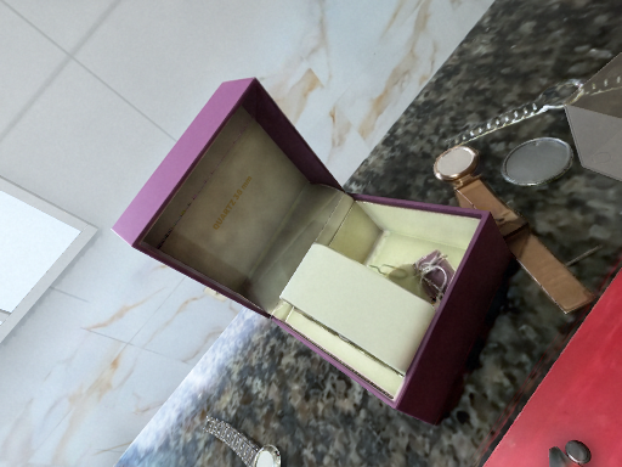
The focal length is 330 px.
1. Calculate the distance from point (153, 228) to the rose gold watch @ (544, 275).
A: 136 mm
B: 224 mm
B
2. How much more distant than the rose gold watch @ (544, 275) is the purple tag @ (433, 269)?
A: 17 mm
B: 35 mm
B
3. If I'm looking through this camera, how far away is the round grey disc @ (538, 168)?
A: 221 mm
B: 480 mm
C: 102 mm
A
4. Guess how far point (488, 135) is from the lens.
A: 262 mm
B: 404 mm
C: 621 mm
A
